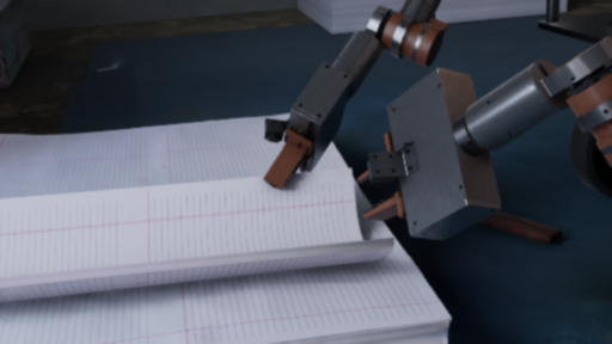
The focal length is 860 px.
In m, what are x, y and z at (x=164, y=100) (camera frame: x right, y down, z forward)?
(-0.360, -0.181, 2.183)

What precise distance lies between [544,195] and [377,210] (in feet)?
2.117

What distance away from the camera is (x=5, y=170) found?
4.615 ft

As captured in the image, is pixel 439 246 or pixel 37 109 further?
pixel 37 109

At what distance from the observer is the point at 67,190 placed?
130.7 cm

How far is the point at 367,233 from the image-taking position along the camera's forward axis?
1.107 metres

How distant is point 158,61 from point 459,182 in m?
1.991

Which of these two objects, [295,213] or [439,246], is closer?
[295,213]

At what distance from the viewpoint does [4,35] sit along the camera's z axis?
2.471 m

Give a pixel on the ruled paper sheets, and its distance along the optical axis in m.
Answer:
[31,252], 1.022 m

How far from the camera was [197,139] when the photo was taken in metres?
1.537

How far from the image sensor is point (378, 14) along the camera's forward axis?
3.927ft

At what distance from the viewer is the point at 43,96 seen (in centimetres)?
230.6

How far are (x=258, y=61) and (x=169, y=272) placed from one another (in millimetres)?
1707

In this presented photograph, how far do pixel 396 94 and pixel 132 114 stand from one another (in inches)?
25.43

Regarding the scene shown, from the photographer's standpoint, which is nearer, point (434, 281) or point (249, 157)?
point (434, 281)

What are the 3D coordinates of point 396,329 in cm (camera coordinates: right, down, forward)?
(9.2, 16.1, 88.0)

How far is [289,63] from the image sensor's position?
2515mm
